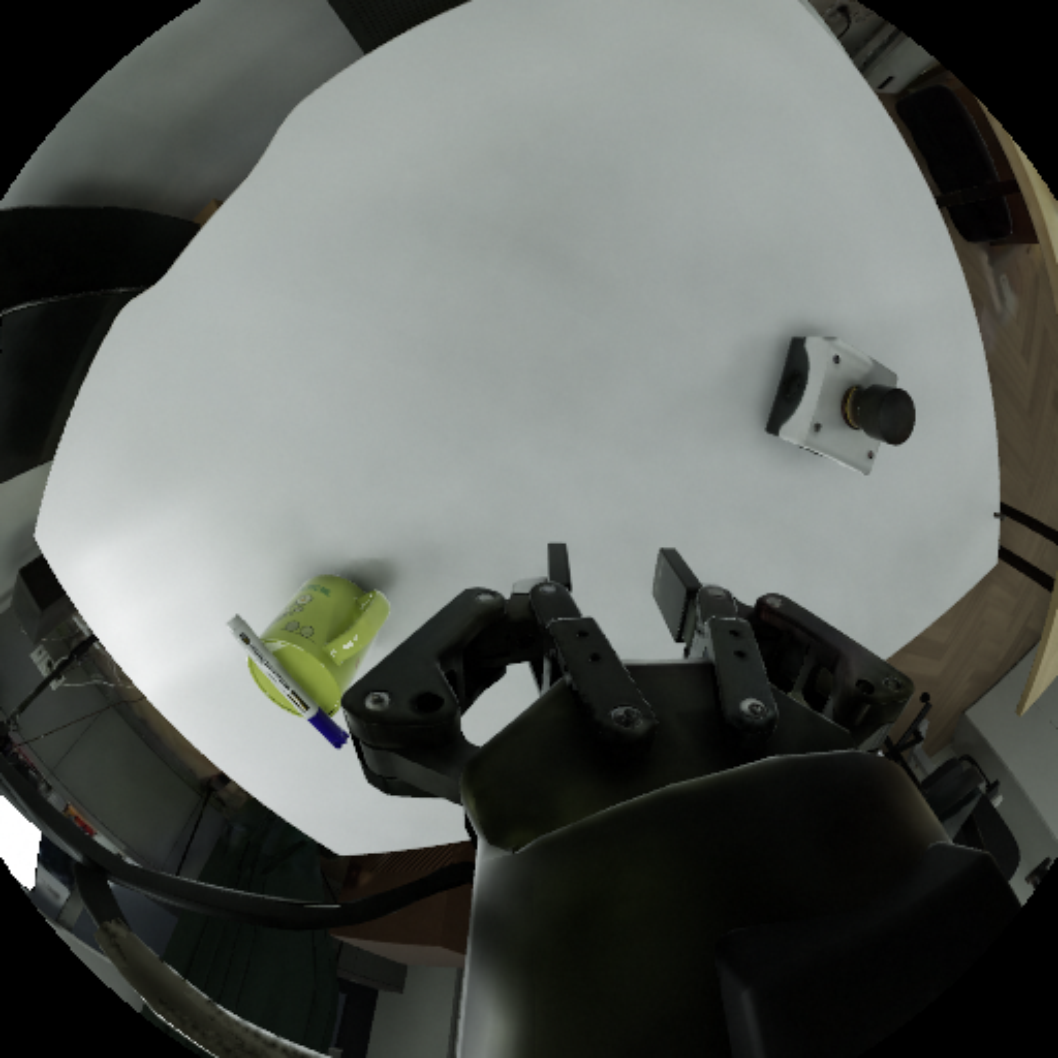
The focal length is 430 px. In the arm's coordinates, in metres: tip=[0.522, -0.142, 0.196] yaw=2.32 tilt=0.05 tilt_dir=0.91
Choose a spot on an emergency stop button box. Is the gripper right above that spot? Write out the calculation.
Emergency stop button box: pixel (833, 410)
Where the gripper would land: (579, 469)
Gap right in the image: about 0.165 m
Gap up in the image: about 0.070 m
Image right, in the arm's axes = (cos(yaw), sin(yaw)) = (cos(2.32), sin(2.32)) = (-0.681, 0.732)
Image up, in the arm's axes = (-sin(yaw), cos(yaw)) = (-0.732, -0.681)
Move = gap right * image right + gap up * image up = 0.165 * (-0.681, 0.732) + 0.070 * (-0.732, -0.681) = (-0.164, 0.073) m
Target = tip + move = (0.522, -0.142) + (-0.164, 0.073) = (0.358, -0.069) m
Distance to move = sqrt((-0.164)^2 + 0.073^2) = 0.180 m
Lined up (within 0.02 m)? 0.180 >= 0.02, so no
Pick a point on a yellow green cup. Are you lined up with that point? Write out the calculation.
Yellow green cup: pixel (325, 606)
Where the gripper would land: (579, 469)
Gap right in the image: about -0.193 m
Gap up in the image: about -0.102 m
Image right, in the arm's axes = (cos(yaw), sin(yaw)) = (cos(2.32), sin(2.32)) = (-0.681, 0.732)
Image up, in the arm's axes = (-sin(yaw), cos(yaw)) = (-0.732, -0.681)
Move = gap right * image right + gap up * image up = -0.193 * (-0.681, 0.732) + (-0.102) * (-0.732, -0.681) = (0.206, -0.072) m
Target = tip + move = (0.522, -0.142) + (0.206, -0.072) = (0.728, -0.214) m
Distance to move = sqrt(0.206^2 + (-0.072)^2) = 0.218 m
Lined up (within 0.02 m)? 0.218 >= 0.02, so no
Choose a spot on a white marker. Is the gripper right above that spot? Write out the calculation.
White marker: pixel (246, 635)
Where the gripper would land: (579, 469)
Gap right in the image: about -0.229 m
Gap up in the image: about -0.092 m
Image right, in the arm's axes = (cos(yaw), sin(yaw)) = (cos(2.32), sin(2.32)) = (-0.681, 0.732)
Image up, in the arm's axes = (-sin(yaw), cos(yaw)) = (-0.732, -0.681)
Move = gap right * image right + gap up * image up = -0.229 * (-0.681, 0.732) + (-0.092) * (-0.732, -0.681) = (0.223, -0.105) m
Target = tip + move = (0.522, -0.142) + (0.223, -0.105) = (0.745, -0.247) m
Distance to move = sqrt(0.223^2 + (-0.105)^2) = 0.246 m
Lined up (within 0.02 m)? 0.246 >= 0.02, so no
